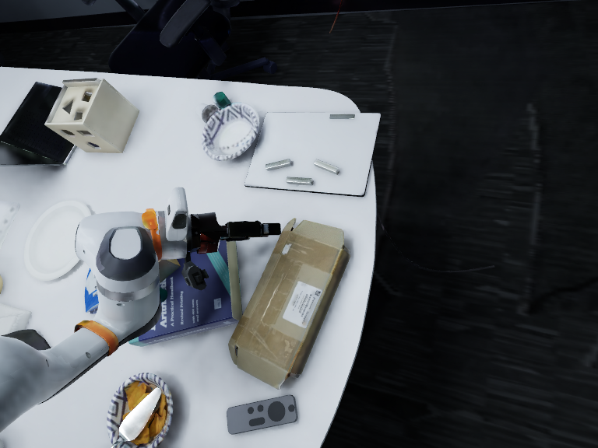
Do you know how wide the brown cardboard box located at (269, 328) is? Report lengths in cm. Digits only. 15.2
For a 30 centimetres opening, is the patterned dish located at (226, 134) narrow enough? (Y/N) Y
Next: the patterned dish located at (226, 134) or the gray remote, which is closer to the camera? gray remote
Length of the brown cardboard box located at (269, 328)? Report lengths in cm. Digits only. 31.7
